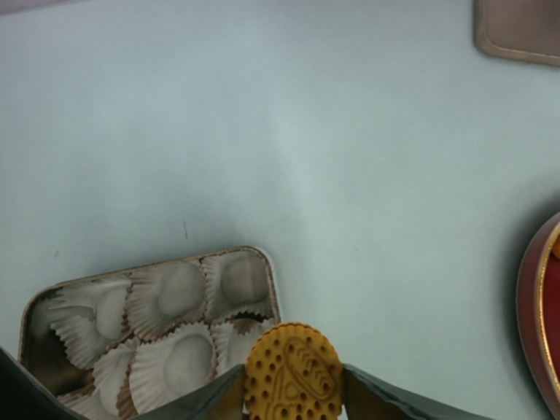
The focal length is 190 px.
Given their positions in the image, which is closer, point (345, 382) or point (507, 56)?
point (345, 382)

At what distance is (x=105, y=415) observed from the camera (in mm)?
174

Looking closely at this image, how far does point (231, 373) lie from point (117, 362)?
0.616 ft

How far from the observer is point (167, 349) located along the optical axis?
185 mm

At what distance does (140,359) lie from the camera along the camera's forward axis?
175mm

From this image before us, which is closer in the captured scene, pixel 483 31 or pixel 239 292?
pixel 239 292

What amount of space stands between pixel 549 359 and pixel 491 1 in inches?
17.73

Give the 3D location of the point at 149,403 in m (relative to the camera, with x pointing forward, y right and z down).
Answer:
(0.168, -0.113, 0.168)

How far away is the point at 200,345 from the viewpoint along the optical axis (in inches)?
7.38

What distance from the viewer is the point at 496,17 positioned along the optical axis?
0.900 ft

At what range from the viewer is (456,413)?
0.045m

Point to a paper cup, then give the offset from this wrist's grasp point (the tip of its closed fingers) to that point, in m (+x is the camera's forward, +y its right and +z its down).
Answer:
(86,340), offset (0.083, -0.185, 0.046)

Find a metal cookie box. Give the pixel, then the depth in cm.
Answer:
[32, 351], 14.4 cm

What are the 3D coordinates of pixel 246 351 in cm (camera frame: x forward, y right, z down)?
(18.6, -3.3, 13.6)

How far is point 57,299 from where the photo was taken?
0.164 m

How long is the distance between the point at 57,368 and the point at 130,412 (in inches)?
2.72

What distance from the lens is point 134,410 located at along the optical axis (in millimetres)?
165

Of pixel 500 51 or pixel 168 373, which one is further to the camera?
pixel 500 51

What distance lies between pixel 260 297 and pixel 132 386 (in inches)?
5.01

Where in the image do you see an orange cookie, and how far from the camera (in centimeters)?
(297, 374), 8.9 centimeters
